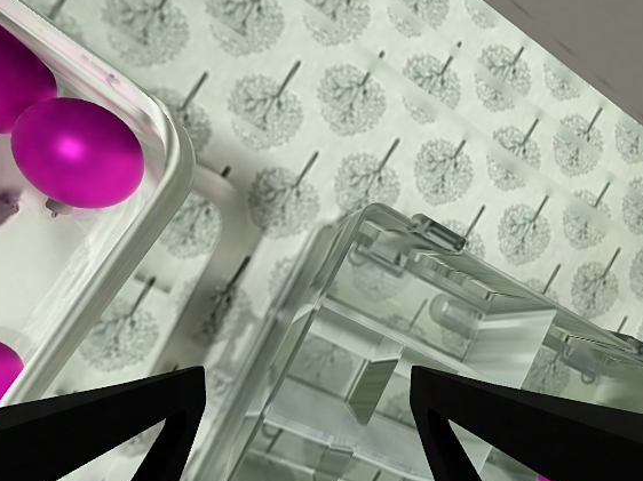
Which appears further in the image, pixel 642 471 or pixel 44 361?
pixel 44 361

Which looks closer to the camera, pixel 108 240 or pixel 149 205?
pixel 149 205

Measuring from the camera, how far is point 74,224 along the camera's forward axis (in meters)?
0.177

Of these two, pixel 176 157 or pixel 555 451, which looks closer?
pixel 555 451

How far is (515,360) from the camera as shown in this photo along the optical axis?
0.195 m

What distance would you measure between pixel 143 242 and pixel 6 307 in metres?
0.126

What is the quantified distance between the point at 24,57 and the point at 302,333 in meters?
0.195

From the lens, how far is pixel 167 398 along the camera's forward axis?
67mm

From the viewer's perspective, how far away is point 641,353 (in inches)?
8.09

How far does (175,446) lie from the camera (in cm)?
7.1

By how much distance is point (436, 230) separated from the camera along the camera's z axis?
0.574 ft

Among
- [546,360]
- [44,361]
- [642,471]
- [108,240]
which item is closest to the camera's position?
[642,471]

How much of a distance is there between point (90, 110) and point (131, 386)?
0.145m

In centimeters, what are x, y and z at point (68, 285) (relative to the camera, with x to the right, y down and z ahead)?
(-16.0, 3.0, 17.5)

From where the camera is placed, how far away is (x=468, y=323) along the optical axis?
0.233 m

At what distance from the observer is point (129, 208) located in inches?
7.22

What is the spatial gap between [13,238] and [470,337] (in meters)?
0.324

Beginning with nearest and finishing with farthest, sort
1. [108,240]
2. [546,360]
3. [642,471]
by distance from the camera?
[642,471], [108,240], [546,360]

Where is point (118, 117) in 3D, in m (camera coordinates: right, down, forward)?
(-0.113, -0.066, 0.162)

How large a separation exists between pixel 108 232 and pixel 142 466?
6.24 inches

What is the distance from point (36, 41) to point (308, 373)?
23.2cm

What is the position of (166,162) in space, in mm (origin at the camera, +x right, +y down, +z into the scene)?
(-67, -32, 124)

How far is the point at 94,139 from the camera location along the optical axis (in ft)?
0.450
